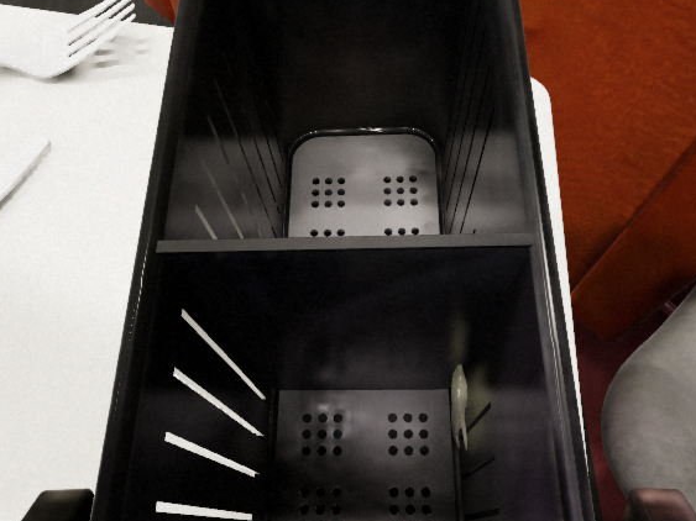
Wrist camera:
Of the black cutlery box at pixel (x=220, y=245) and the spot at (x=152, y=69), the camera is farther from the spot at (x=152, y=69).
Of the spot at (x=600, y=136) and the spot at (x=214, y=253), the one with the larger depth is the spot at (x=600, y=136).
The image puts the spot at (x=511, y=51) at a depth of 101mm.
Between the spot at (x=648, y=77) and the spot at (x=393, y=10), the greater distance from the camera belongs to the spot at (x=648, y=77).
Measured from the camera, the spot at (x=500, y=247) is 88mm away.
